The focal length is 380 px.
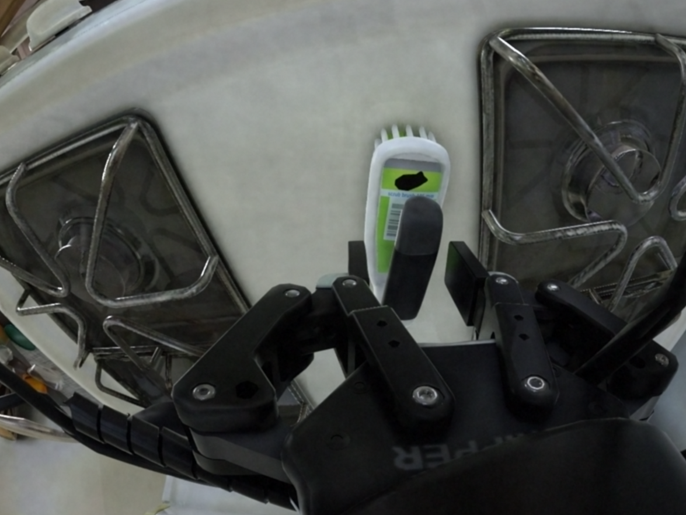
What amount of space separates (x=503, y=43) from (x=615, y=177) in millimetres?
94

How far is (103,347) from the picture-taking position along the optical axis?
1.130ft

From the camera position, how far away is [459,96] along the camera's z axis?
17.9cm

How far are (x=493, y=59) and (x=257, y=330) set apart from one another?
164 mm

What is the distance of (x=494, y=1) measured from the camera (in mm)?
139

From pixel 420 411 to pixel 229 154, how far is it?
176 millimetres

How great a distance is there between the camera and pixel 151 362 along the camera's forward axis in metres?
0.307

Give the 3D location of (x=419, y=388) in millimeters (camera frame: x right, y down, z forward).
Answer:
(16, 27, 74)

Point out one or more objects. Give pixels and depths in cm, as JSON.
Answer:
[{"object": "white green brush", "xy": [398, 197], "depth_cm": 18.6}, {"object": "stove knob", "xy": [51, 23], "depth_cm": 17.2}, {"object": "burner grate", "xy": [119, 149], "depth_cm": 16.4}]

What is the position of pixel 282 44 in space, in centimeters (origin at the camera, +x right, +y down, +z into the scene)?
(-2.8, -9.9, 15.8)

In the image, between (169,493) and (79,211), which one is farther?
(169,493)

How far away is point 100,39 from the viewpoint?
139 mm

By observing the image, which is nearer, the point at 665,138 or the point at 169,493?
the point at 665,138

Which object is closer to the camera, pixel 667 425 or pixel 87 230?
pixel 87 230

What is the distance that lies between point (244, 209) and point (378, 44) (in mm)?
124

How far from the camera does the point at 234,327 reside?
10.1 centimetres

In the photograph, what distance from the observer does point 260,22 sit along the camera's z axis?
14.4 centimetres

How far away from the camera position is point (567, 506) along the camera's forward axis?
0.030m
